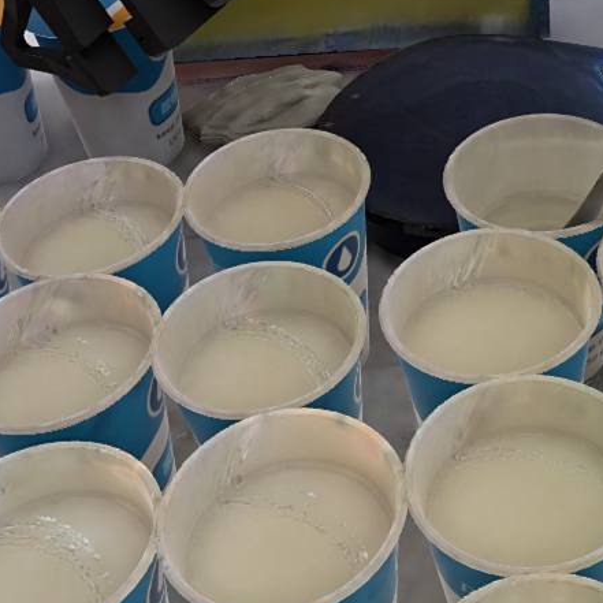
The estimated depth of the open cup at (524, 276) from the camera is 442 mm.
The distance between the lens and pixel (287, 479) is 398 mm.
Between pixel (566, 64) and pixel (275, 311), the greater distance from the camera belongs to pixel (566, 64).
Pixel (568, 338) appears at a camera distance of 423 mm.
